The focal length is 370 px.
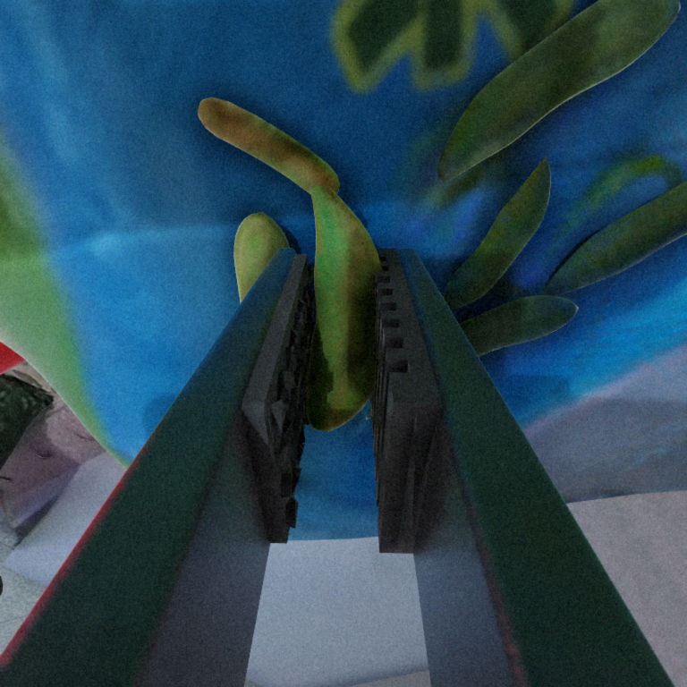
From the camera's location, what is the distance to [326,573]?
58.64 inches

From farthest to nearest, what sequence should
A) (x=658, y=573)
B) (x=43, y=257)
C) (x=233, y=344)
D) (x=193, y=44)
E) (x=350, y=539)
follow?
(x=350, y=539) > (x=658, y=573) > (x=43, y=257) > (x=193, y=44) > (x=233, y=344)

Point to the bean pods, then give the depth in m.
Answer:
(572,55), 0.064 m

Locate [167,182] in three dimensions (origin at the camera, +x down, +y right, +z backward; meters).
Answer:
(-0.031, -0.033, -0.070)

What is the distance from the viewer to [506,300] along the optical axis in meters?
0.09

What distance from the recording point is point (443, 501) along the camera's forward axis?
0.03 metres

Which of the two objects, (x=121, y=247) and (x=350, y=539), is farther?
(x=350, y=539)

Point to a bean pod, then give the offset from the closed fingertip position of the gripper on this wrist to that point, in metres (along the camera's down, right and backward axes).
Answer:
(341, 323), offset (0.003, -0.001, 0.016)

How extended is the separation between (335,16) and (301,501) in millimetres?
109

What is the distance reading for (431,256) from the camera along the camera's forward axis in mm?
83

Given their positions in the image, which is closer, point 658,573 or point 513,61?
point 513,61

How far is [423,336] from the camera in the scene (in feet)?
0.13

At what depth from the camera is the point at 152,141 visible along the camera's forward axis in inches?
2.63

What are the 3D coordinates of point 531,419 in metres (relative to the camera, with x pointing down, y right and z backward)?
(0.019, 0.047, -0.092)

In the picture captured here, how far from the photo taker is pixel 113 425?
0.10 metres

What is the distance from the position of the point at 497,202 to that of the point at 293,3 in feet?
0.17

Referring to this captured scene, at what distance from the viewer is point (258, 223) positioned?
0.07 meters

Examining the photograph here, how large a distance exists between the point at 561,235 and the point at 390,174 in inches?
1.66

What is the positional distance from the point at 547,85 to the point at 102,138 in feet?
0.26
